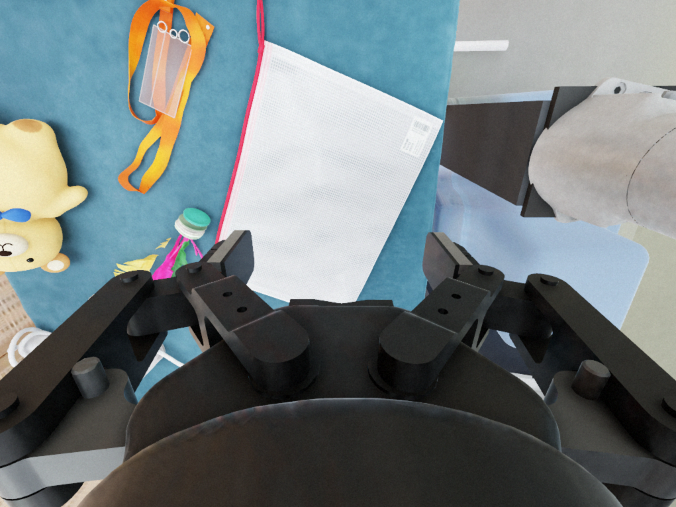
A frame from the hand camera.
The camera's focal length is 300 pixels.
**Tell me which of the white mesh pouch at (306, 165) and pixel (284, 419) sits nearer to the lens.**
Pixel (284, 419)

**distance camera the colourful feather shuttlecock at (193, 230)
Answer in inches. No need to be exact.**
~17 inches

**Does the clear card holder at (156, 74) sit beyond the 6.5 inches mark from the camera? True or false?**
True

